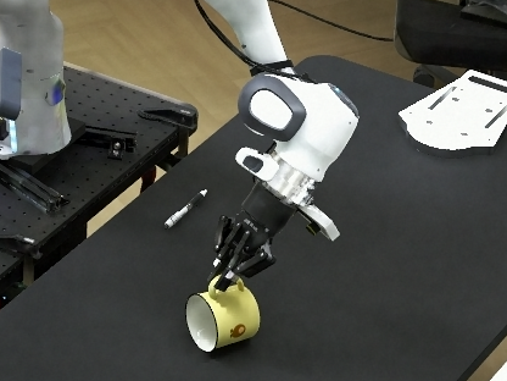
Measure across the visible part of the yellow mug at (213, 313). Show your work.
True size ≈ 12.1 cm
Edges: (186, 324), (254, 298)
Size in pixels = sqrt((254 - 186)^2 + (324 - 298)^2) = 73 px
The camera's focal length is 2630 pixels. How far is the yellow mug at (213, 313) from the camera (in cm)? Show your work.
Depth = focal length * true size / size in pixels = 2630 * 12.1 / 73 = 435.9 cm
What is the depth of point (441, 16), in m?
5.784
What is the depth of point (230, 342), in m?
4.133
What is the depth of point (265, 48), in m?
4.165
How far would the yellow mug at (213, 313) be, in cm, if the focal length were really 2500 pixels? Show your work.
Depth = focal length * true size / size in pixels = 2500 * 12.1 / 73 = 414.4 cm
